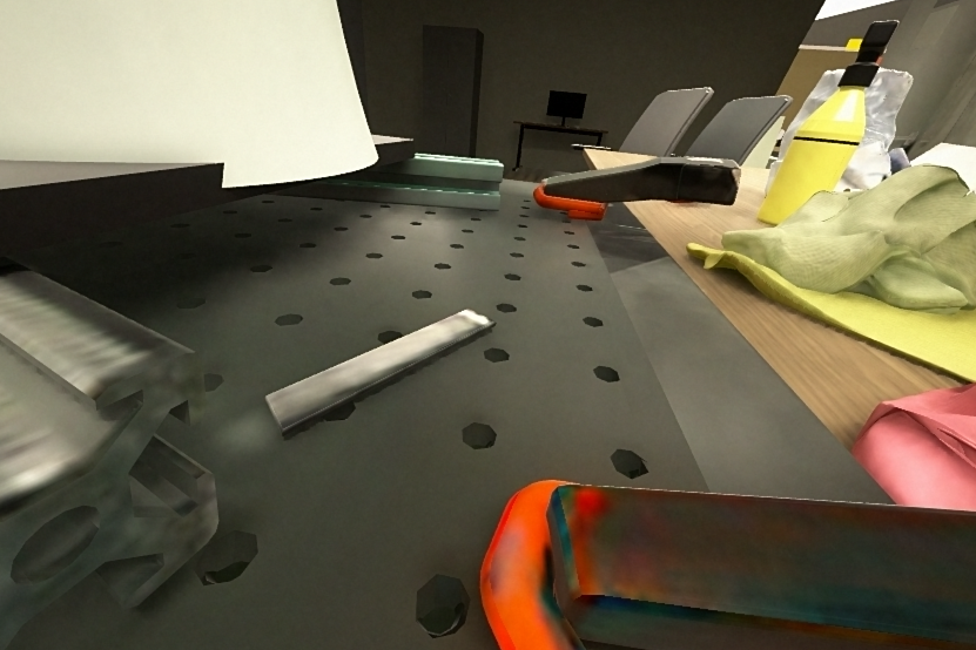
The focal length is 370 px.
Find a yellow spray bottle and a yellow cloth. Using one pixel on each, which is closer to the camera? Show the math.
Yellow spray bottle: at (801, 170), depth: about 52.7 cm
Yellow cloth: at (970, 345), depth: about 24.9 cm
Comparison: 24.9 < 52.7
Closer: yellow cloth
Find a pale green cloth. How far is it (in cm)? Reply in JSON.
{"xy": [926, 209], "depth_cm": 32.4}
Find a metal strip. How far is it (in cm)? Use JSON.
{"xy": [324, 394], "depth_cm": 6.2}
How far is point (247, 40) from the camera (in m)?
0.08
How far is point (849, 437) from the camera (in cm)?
16.5
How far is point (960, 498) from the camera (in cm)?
11.6
